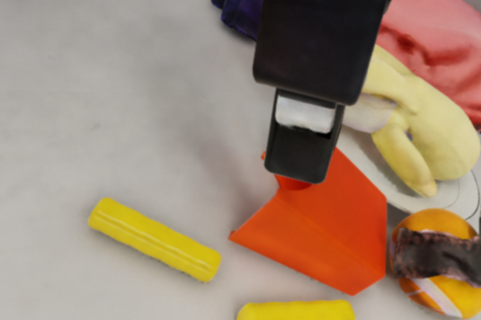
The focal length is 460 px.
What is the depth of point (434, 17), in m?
0.42
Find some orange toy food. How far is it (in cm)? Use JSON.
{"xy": [443, 243], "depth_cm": 22.3}
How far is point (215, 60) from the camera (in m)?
0.31
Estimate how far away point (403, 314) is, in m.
0.23
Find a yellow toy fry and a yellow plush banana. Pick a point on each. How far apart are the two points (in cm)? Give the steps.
Yellow toy fry: at (155, 242), depth ≈ 17.6 cm
Yellow plush banana: at (396, 99), depth ≈ 27.8 cm
Gap in the image plane ≈ 13.6 cm
Depth gap = 27.8 − 17.6 = 10.2 cm
Straight-line distance = √(gap in the image plane² + depth gap²) = √(13.6² + 10.2²) = 17.0 cm
